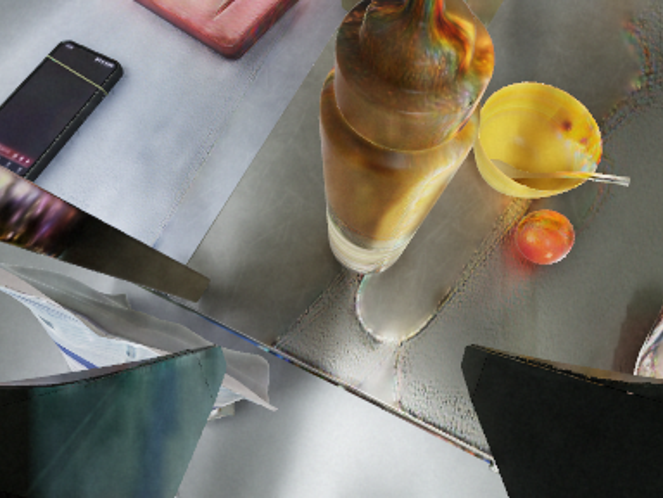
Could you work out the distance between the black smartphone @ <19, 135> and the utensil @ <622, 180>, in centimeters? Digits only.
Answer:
57
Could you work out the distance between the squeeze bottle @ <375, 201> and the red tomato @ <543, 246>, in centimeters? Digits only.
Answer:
21
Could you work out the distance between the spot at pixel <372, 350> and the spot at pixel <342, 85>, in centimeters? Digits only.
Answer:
24
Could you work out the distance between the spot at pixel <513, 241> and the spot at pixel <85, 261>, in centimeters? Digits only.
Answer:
34
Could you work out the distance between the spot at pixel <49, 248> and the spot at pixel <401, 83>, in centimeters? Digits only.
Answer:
16
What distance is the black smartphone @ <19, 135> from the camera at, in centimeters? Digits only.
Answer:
38
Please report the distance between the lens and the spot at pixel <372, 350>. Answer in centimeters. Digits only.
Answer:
30
